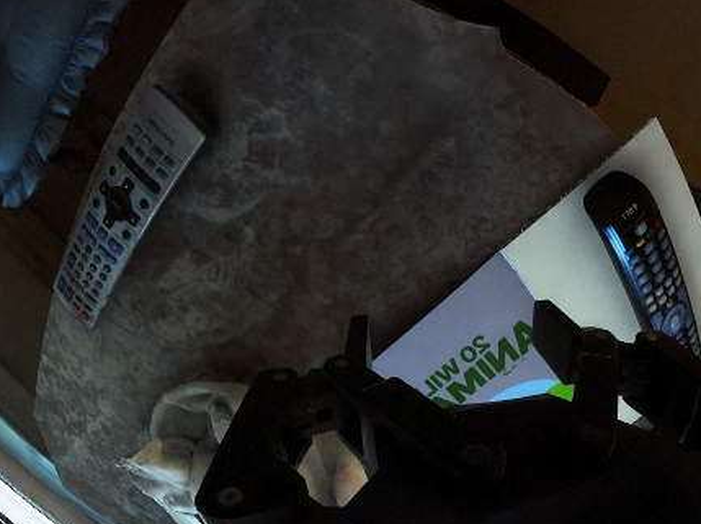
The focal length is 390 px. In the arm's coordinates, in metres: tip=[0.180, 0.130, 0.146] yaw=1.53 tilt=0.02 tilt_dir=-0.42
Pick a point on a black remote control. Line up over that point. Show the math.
Black remote control: pixel (631, 226)
Spot straight below the gripper: (427, 265)
Gap right in the image ≈ 0.122 m
Gap up in the image ≈ 0.029 m
Image right, in the arm's axes = (cos(yaw), sin(yaw)) = (cos(1.53), sin(1.53)) = (0.041, 0.999)
Image up, in the arm's axes = (-sin(yaw), cos(yaw)) = (-0.999, 0.041)
Move = gap right · image right + gap up · image up = 0.122 · (0.041, 0.999) + 0.029 · (-0.999, 0.041) = (-0.024, 0.123) m
New position = tip + move = (0.180, 0.130) + (-0.024, 0.123) = (0.156, 0.253) m
Length of the move = √((-0.024)² + 0.123²) = 0.125 m
Lined up before moving (within 0.02 m)? 0.125 ≥ 0.02, so no
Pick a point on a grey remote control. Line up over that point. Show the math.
Grey remote control: pixel (164, 124)
Spot straight below the gripper: (427, 265)
Gap right in the image ≈ -0.147 m
Gap up in the image ≈ 0.104 m
Image right, in the arm's axes = (cos(yaw), sin(yaw)) = (cos(1.53), sin(1.53)) = (0.041, 0.999)
Image up, in the arm's axes = (-sin(yaw), cos(yaw)) = (-0.999, 0.041)
Move = gap right · image right + gap up · image up = -0.147 · (0.041, 0.999) + 0.104 · (-0.999, 0.041) = (-0.110, -0.143) m
New position = tip + move = (0.180, 0.130) + (-0.110, -0.143) = (0.070, -0.013) m
Length of the move = √((-0.110)² + (-0.143)²) = 0.180 m
Lined up before moving (within 0.02 m)? 0.180 ≥ 0.02, so no
